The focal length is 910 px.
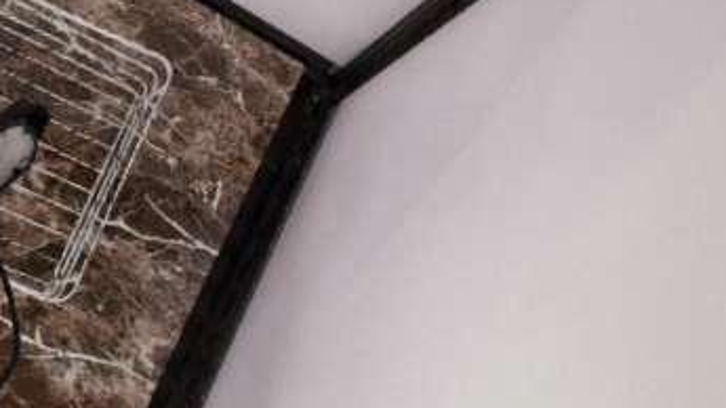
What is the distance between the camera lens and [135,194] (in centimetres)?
110.0

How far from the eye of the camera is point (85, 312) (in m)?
1.046

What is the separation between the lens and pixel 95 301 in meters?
1.054

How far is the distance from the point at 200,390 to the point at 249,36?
1.532 ft

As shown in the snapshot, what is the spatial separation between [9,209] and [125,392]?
25.2cm

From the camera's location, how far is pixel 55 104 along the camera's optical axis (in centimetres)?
107.8

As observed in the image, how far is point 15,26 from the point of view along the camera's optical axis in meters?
1.075

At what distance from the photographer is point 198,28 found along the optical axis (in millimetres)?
1181

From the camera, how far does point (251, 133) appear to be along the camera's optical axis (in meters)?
1.183

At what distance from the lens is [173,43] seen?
1.161 m

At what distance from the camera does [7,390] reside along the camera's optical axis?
0.993 meters

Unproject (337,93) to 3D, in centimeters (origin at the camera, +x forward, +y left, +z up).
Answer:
(129.5, 3.8, 15.9)

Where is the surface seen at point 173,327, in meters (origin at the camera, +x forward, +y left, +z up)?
(1.088, 0.229, -0.148)

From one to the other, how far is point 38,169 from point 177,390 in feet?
1.045

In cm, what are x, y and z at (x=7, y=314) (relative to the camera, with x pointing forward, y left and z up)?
(100.8, 40.4, -12.5)
